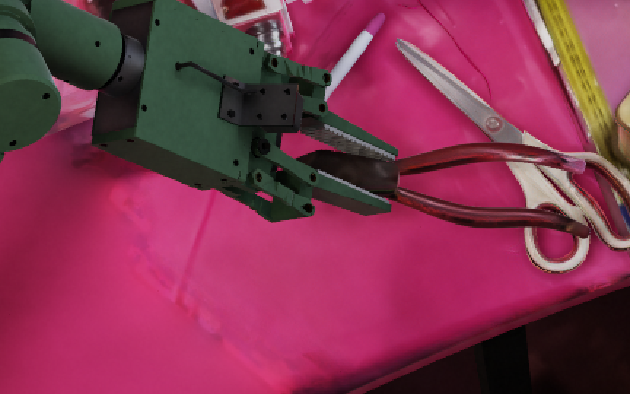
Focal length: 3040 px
How far into the scene is the white handled scissors at x=489, y=126, counting from the camera (m)? Tell me briefly. Roughly 2.01 metres.
What distance is the point at x=563, y=221 from the camera at (m)? Tell me briefly. Approximately 1.93 metres.
what is distance of the point at x=203, y=186 to the camera
Measure in m. Tell me briefly. It's roughly 1.86 metres from the lens.
